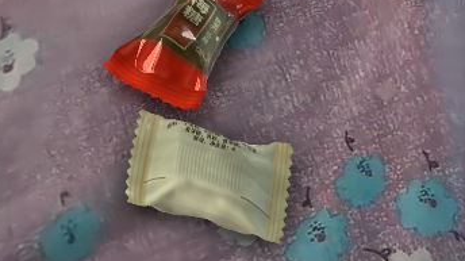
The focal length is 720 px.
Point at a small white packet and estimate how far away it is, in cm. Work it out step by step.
Position in the image: (227, 195)
Edges: (131, 157), (289, 194)
Size in pixels = √((289 − 131)² + (194 − 157)²) = 162 px
Real size ≈ 5.5 cm
Depth = focal length × real size ÷ size in pixels = 720 × 5.5 ÷ 162 = 24.4 cm
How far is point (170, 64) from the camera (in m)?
0.253
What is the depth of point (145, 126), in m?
0.246
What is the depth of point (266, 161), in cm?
24.4
